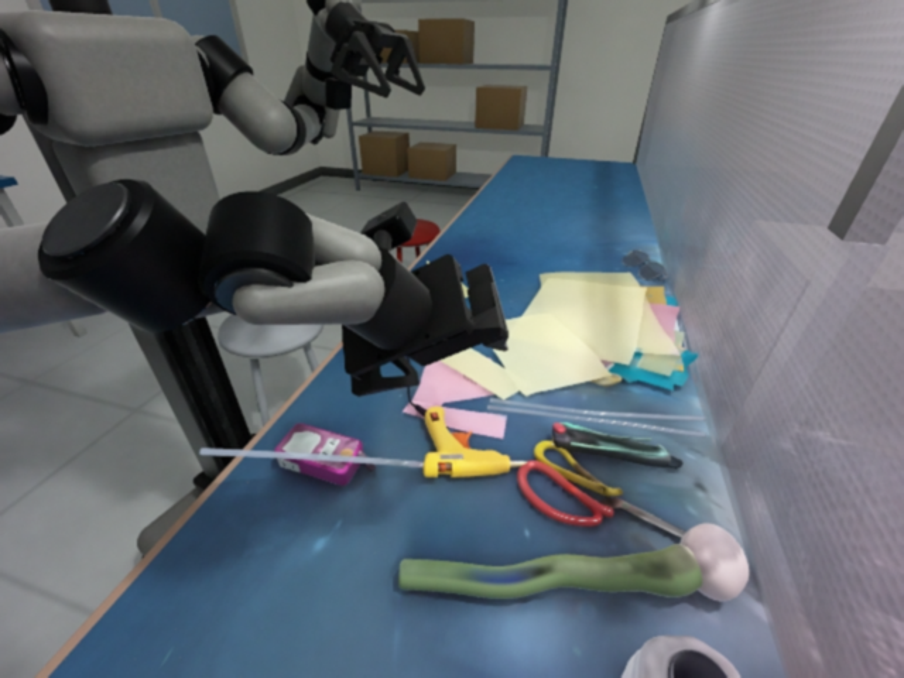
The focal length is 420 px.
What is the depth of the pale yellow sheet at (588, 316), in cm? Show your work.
True size: about 21.1 cm
Opposite edges: (528, 306), (639, 326)
Apparent size = sqrt((639 - 528)^2 + (326 - 306)^2) = 113 px
Depth = focal length * true size / apparent size = 420 * 21.1 / 113 = 78.4 cm
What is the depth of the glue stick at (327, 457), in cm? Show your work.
True size: about 24.5 cm
Opposite edges: (200, 450), (423, 463)
Apparent size = sqrt((423 - 200)^2 + (463 - 450)^2) = 223 px
Depth = focal length * true size / apparent size = 420 * 24.5 / 223 = 46.1 cm
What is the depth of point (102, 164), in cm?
54.2
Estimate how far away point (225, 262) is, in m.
0.20
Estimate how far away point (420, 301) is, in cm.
28.3
